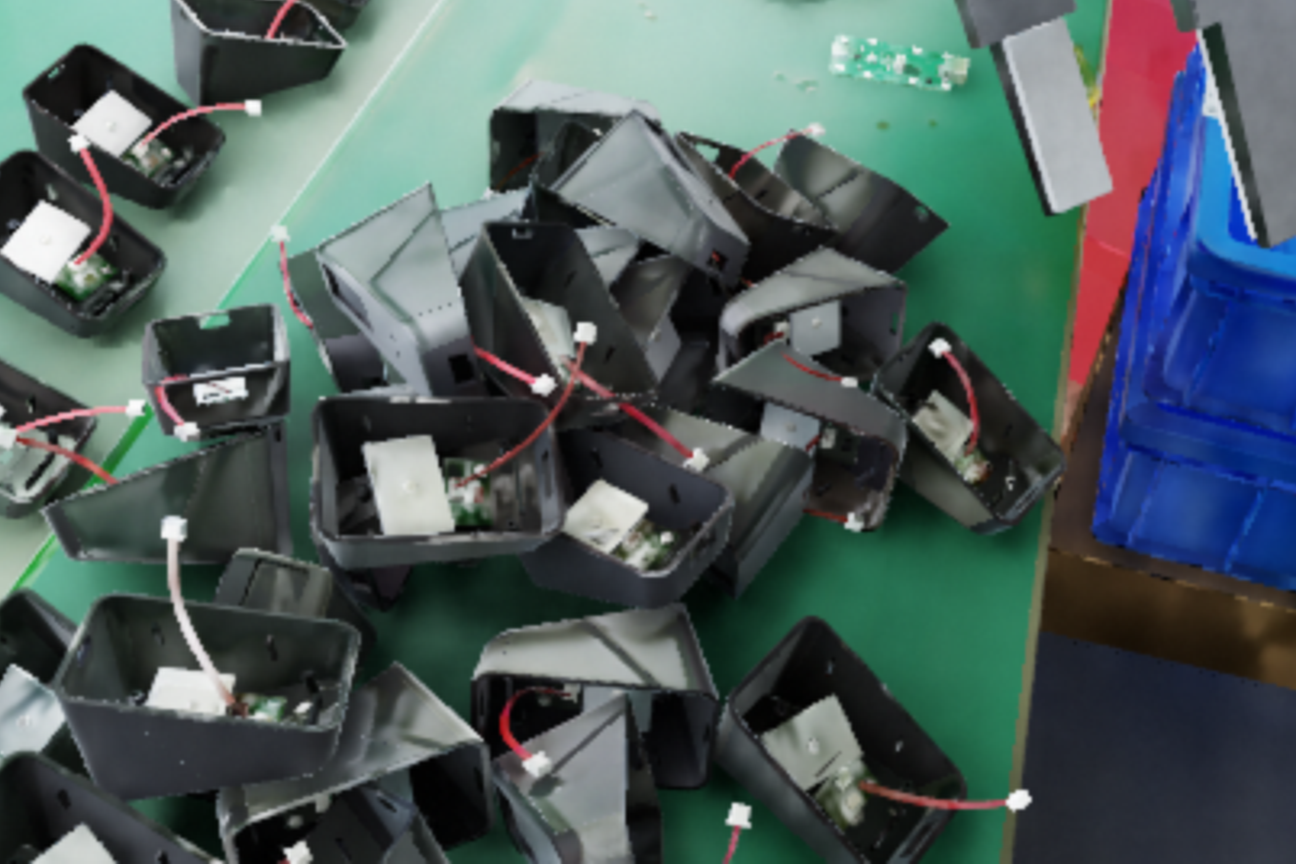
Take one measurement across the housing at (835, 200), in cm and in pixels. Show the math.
True size ≈ 6.5 cm
Edge pixels: (773, 167), (923, 248)
Apparent size = √((923 − 773)² + (248 − 167)²) = 170 px
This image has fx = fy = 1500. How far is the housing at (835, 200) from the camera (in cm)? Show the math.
Depth = focal length × true size ÷ apparent size = 1500 × 6.5 ÷ 170 = 57.4 cm
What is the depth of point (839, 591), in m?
0.469
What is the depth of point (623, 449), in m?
0.445
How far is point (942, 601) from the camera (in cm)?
47.0
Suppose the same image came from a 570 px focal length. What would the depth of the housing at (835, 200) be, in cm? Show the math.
Depth = focal length × true size ÷ apparent size = 570 × 6.5 ÷ 170 = 21.8 cm
